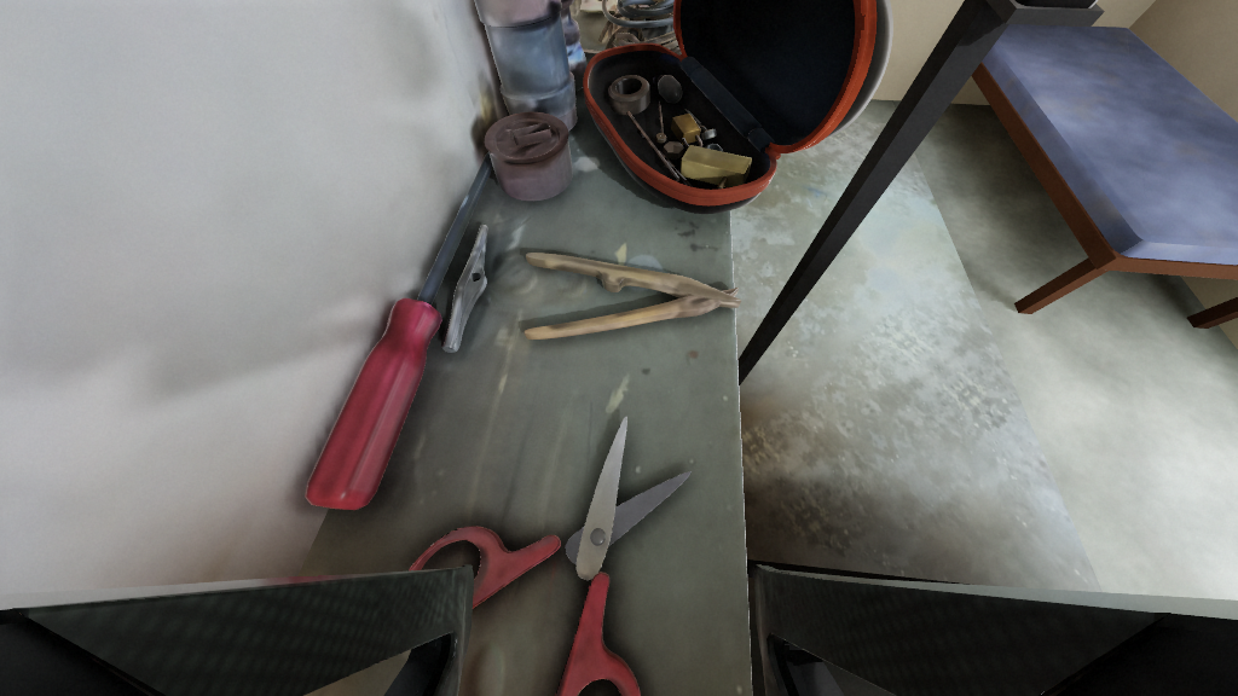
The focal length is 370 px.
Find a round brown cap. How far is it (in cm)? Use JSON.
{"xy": [539, 170], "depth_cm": 23.1}
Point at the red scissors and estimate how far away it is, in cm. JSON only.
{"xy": [586, 641], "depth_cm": 13.2}
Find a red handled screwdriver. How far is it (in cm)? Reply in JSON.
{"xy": [352, 458], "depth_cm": 14.7}
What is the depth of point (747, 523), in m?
1.38
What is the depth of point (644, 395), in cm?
18.4
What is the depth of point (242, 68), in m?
0.11
